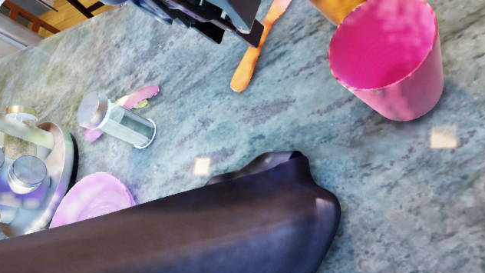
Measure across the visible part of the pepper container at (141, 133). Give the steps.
Actual size ≈ 4.4 cm
Opposite edges: (120, 141), (133, 110)
Size in the image = sqrt((133 - 120)^2 + (141 - 110)^2) = 34 px
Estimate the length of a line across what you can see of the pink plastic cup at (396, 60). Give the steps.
Actual size ≈ 7.9 cm
Opposite edges: (327, 60), (442, 60)
Size in the image = 442 - 327 = 115 px
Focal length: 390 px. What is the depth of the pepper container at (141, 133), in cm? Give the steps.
Depth = focal length * actual size / size in the image = 390 * 4.4 / 34 = 50.5 cm
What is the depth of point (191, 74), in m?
0.521
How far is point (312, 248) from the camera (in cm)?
29.0
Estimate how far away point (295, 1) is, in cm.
45.2
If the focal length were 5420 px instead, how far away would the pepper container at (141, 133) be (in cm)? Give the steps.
Depth = focal length * actual size / size in the image = 5420 * 4.4 / 34 = 701.4 cm
